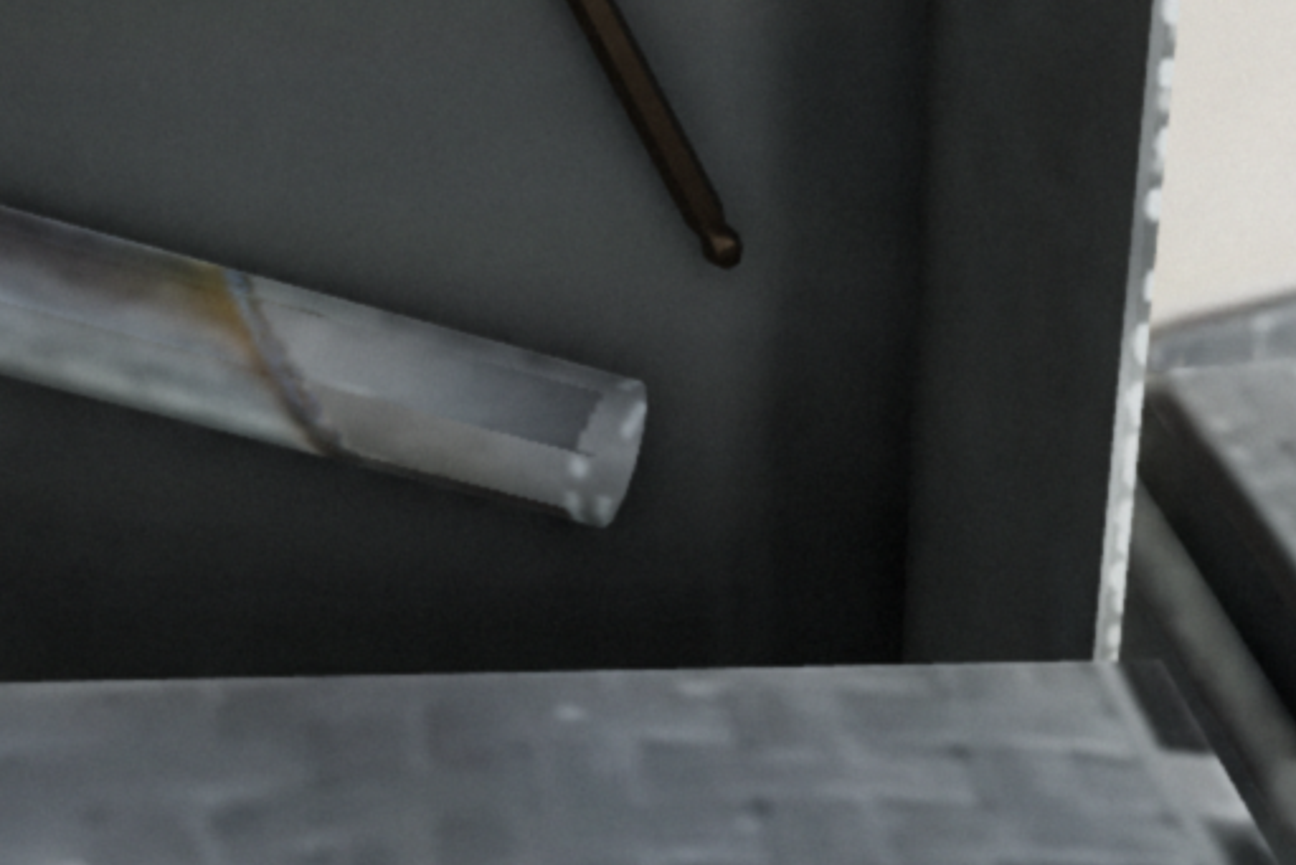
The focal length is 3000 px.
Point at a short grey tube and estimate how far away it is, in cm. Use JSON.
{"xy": [308, 379], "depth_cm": 56.8}
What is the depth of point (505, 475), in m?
0.58
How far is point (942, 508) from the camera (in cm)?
59.5
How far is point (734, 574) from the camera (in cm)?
63.2
